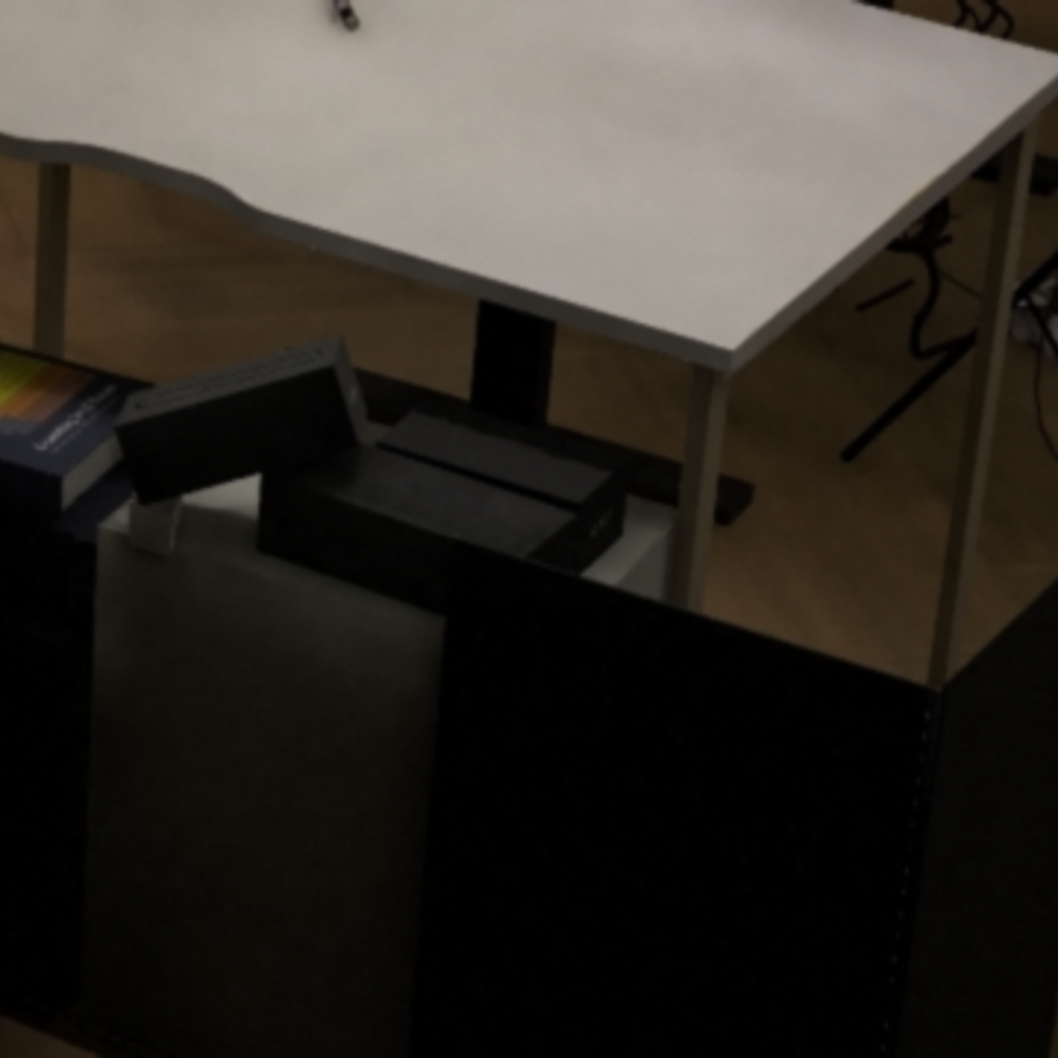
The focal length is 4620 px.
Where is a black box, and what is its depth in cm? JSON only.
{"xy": [186, 421], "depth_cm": 392.5}
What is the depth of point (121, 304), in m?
5.59
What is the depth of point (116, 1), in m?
4.53
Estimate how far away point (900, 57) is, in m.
4.52
